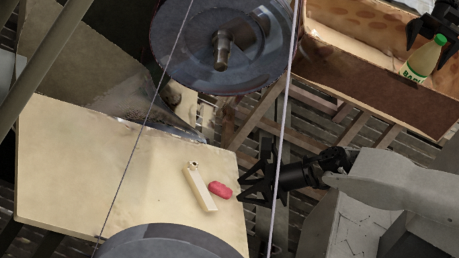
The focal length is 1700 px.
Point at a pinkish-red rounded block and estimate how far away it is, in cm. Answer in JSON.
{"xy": [216, 189], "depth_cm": 358.9}
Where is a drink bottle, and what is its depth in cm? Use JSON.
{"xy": [421, 70], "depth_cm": 414.5}
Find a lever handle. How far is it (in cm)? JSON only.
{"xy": [200, 194], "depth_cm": 354.3}
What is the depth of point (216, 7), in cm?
363.7
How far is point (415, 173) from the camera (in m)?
3.47
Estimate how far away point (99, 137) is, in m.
3.53
